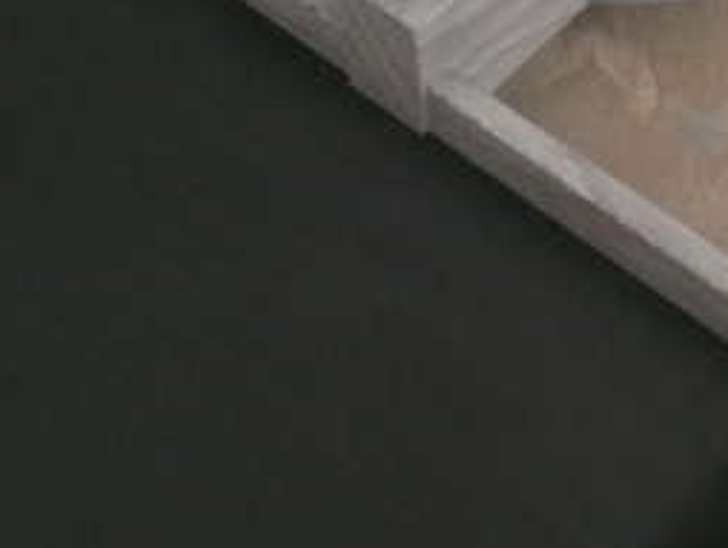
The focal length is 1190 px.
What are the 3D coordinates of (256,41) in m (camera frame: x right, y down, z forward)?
(-0.013, -0.029, 0.149)

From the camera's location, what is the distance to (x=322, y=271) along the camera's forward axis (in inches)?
5.17

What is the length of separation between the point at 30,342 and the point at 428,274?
0.140 feet

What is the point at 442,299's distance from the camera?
128mm

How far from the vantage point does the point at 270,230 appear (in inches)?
5.30

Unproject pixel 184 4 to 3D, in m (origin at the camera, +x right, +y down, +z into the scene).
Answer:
(-0.022, -0.034, 0.153)

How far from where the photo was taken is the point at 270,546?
0.116m

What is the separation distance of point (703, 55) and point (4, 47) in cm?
9.4

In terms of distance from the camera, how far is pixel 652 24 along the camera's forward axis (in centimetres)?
16.9

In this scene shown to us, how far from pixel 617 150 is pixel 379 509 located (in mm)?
71

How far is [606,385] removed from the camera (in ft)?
0.399

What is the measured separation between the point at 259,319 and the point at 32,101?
0.042 meters

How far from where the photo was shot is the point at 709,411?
119 millimetres

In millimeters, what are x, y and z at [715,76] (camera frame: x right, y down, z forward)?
(50, -28, 167)

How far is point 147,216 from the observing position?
0.449ft

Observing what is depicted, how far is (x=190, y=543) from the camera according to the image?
0.117 metres
